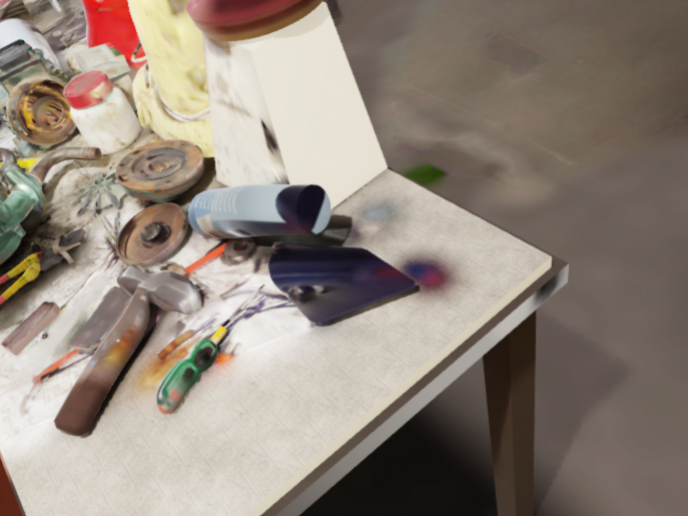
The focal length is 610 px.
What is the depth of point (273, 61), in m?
0.658
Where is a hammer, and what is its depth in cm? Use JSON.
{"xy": [106, 362], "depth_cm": 66.1}
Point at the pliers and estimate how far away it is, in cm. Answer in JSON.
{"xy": [35, 267], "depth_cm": 83.7}
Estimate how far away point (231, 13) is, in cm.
63.0
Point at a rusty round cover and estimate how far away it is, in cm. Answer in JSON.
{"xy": [162, 238], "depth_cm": 81.1}
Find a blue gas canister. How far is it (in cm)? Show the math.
Pixel: (236, 208)
Edges: (258, 184), (260, 235)
Span in pixels = √((260 - 258)² + (235 - 184)²) = 51 px
Physical span ≈ 5.7 cm
Depth = focal length × physical span / span in pixels = 610 × 5.7 / 51 = 68.2 cm
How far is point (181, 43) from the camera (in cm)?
80.5
